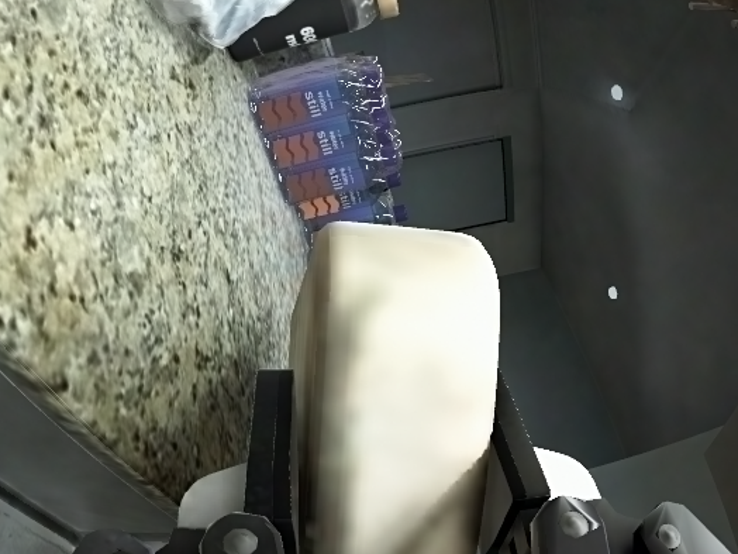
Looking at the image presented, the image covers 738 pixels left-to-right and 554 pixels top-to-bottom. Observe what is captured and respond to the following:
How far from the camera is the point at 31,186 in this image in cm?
17.9

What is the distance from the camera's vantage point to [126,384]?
0.227 metres

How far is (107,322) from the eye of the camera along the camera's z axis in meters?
0.224

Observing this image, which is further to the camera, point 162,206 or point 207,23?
point 207,23

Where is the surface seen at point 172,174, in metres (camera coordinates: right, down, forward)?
(-0.151, -0.082, 0.342)

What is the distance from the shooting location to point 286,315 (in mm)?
602

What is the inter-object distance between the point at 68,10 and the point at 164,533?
0.370 m

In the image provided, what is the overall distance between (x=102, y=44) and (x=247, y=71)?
1.412 feet

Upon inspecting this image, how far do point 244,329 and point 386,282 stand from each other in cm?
37.6

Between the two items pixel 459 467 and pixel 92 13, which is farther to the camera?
pixel 92 13

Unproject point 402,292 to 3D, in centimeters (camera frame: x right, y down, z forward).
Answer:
(0.6, 0.3, 8.1)

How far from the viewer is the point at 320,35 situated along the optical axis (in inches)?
22.60

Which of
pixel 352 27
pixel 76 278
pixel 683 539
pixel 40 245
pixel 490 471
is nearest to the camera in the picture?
pixel 683 539

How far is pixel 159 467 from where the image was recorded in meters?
0.238

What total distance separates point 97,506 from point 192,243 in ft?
0.701

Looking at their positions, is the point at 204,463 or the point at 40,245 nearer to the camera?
the point at 40,245

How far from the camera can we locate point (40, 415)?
0.197 metres

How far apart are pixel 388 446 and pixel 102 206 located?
233 millimetres

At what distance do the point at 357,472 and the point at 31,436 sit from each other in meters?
0.235

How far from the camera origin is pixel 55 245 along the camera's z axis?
0.191 metres

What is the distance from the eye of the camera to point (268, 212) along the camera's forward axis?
619mm

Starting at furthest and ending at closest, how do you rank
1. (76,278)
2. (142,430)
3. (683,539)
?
(142,430) > (76,278) > (683,539)

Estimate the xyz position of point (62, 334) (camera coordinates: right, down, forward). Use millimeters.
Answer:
(-139, 25, 185)
